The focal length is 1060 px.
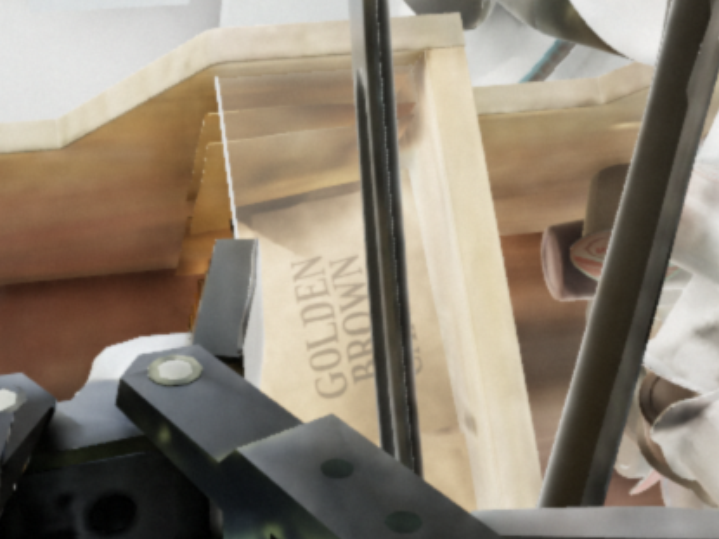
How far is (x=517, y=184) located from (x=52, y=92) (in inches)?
23.25

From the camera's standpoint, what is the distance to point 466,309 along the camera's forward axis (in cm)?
21.0

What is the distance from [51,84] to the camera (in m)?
0.82

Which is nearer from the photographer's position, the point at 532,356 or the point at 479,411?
the point at 479,411

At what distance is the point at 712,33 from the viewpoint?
0.510 ft

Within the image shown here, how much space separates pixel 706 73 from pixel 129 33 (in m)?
0.69

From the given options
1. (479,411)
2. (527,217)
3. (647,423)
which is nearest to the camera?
(479,411)

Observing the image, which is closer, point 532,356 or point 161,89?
point 161,89

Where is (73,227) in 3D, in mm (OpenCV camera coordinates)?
(-84, -12, 307)

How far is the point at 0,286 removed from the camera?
35.8 centimetres

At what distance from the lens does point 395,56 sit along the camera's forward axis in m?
0.22

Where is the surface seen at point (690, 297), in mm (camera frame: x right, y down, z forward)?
(88, 7, 288)

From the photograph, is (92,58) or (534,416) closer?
(534,416)

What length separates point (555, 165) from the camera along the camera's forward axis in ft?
1.06

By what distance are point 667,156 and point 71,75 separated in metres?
0.73

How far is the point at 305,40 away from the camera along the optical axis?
21.7 cm

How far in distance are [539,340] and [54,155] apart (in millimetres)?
211

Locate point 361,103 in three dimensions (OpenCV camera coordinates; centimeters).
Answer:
(0.0, -2.5, 15.7)

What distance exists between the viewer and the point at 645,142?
162 millimetres

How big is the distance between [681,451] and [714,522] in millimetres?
193

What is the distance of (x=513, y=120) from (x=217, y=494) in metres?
0.19

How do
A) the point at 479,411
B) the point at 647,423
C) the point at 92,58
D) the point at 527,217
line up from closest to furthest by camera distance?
the point at 479,411 → the point at 647,423 → the point at 527,217 → the point at 92,58

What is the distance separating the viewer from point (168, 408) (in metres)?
0.11
